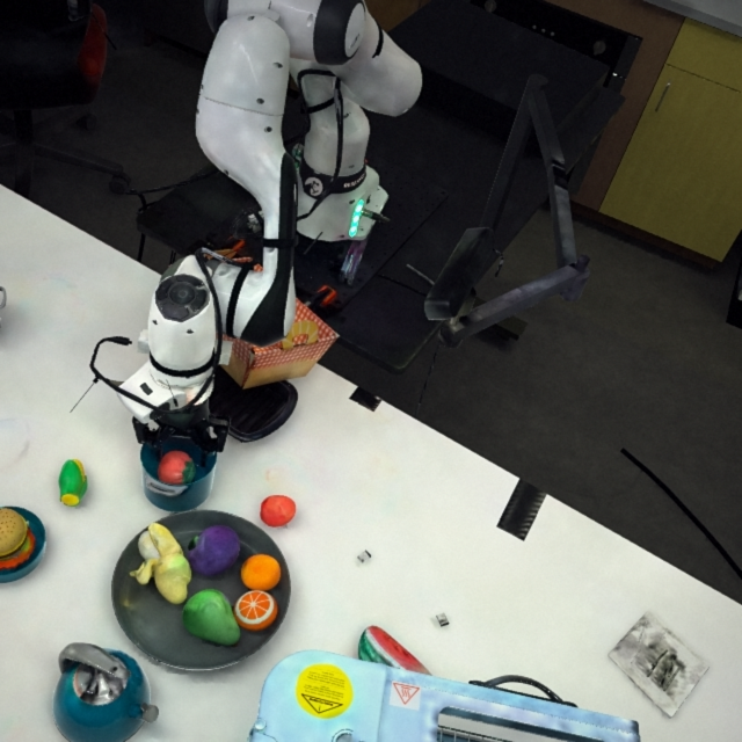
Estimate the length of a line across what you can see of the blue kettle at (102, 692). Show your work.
Physical size ≈ 12.0 cm
Edge pixels: (53, 692), (150, 692)
Size in pixels = 150 - 53 = 97 px
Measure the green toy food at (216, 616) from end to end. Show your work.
Physical size ≈ 7.4 cm
Edge pixels: (184, 607), (236, 622)
Size in pixels = √((236 - 184)² + (622 - 607)²) = 54 px
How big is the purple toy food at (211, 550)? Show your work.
Physical size ≈ 7.2 cm
Edge pixels: (189, 550), (239, 550)
Size in pixels = 239 - 189 = 50 px
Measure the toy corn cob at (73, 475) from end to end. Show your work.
Physical size ≈ 7.1 cm
Edge pixels: (73, 459), (73, 506)
Size in pixels = 506 - 459 = 47 px
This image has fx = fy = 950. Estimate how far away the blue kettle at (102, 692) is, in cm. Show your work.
Distance = focal length × physical size / size in pixels = 950 × 12.0 / 97 = 117.5 cm
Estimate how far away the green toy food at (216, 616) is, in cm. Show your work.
Distance = focal length × physical size / size in pixels = 950 × 7.4 / 54 = 130.2 cm
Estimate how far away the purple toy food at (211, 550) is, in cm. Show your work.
Distance = focal length × physical size / size in pixels = 950 × 7.2 / 50 = 136.8 cm
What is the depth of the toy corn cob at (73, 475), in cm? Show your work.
Distance = focal length × physical size / size in pixels = 950 × 7.1 / 47 = 143.5 cm
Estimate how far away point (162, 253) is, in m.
2.94
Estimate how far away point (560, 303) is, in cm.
311.5
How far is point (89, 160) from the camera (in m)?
3.00
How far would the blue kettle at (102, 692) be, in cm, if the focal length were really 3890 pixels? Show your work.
Distance = focal length × physical size / size in pixels = 3890 × 12.0 / 97 = 481.2 cm
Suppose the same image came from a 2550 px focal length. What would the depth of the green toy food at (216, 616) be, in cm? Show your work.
Distance = focal length × physical size / size in pixels = 2550 × 7.4 / 54 = 349.4 cm
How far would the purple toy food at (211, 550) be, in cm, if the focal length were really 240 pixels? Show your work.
Distance = focal length × physical size / size in pixels = 240 × 7.2 / 50 = 34.6 cm
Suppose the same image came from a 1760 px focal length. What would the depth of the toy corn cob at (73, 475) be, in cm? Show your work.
Distance = focal length × physical size / size in pixels = 1760 × 7.1 / 47 = 265.9 cm
